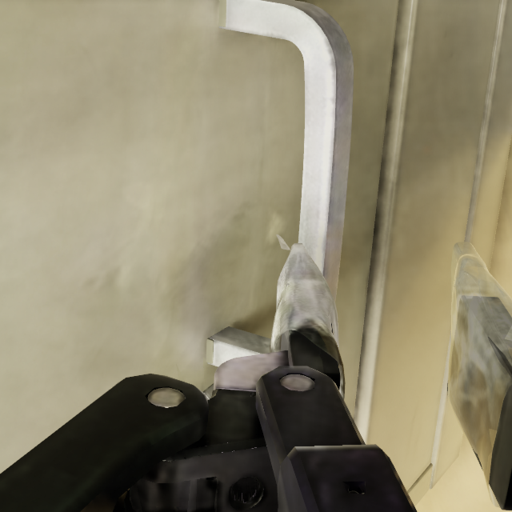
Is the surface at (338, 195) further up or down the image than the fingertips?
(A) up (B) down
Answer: (A)
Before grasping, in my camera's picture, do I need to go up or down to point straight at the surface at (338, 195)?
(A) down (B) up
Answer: (B)
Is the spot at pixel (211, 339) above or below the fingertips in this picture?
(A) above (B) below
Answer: (B)
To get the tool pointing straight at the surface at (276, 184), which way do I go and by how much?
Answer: 15 mm to the left / 2 mm up
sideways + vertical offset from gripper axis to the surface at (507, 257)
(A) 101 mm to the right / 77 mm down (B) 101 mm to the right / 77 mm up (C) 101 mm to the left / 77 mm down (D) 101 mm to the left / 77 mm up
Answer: (A)
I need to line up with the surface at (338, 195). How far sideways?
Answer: 3 mm to the left
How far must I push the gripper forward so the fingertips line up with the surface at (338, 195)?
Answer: 18 mm
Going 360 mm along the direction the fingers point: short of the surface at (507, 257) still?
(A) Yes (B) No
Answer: (B)
